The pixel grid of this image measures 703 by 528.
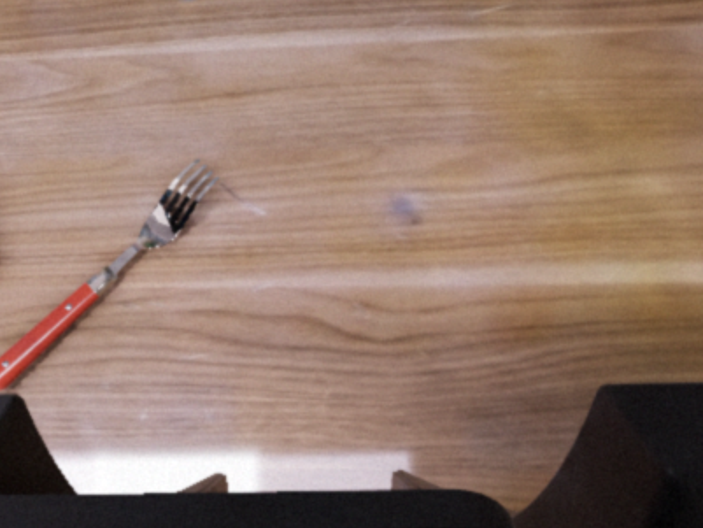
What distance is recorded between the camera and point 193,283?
380 millimetres

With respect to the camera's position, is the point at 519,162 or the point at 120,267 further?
the point at 519,162

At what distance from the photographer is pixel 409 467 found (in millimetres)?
356

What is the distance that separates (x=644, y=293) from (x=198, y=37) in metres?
0.341

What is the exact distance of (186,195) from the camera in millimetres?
379

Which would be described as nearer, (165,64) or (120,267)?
(120,267)

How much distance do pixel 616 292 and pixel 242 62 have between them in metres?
0.287

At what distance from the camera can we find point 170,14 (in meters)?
0.428

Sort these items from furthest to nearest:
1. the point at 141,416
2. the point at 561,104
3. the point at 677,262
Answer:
the point at 561,104, the point at 677,262, the point at 141,416

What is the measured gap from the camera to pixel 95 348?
37.0 centimetres

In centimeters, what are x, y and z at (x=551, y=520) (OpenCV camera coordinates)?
(2.0, 2.6, 6.7)

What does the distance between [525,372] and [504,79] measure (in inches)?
7.62

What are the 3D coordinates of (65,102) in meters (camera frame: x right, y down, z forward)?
(-0.207, -0.117, 0.411)

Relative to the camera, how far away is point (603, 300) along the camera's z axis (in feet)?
1.246

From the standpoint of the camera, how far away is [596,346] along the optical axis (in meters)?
0.373

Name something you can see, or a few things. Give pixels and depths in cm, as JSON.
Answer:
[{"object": "fork", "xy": [2, 371], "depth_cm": 35.5}]

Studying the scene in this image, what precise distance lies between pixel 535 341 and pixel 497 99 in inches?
6.34

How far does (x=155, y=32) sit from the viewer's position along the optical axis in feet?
1.393
